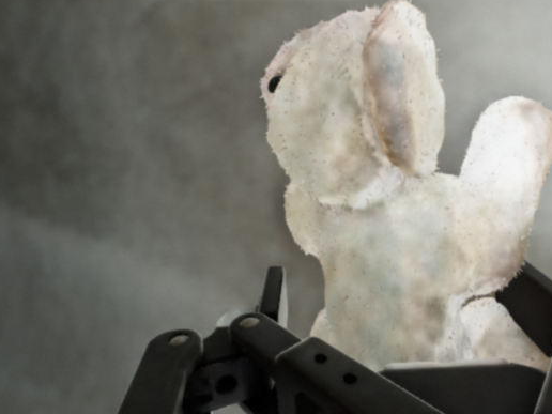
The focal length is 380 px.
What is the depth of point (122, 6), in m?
0.180
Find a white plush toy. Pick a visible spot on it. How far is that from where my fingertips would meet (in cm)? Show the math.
Where the fingertips would meet: pixel (385, 267), depth ~ 16.8 cm
White plush toy: pixel (350, 159), depth ~ 10.5 cm
Forward = object depth - fingertip depth = 10.5 - 16.8 = -6.3 cm
Right of the fingertips ~ -2.1 cm
Down from the fingertips ~ -3.9 cm
Straight-line distance = sqrt(forward**2 + right**2 + down**2) = sqrt((-6.3)**2 + (-2.1)**2 + (-3.9)**2) = 7.7 cm
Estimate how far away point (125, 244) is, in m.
0.215
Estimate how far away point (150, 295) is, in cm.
22.4
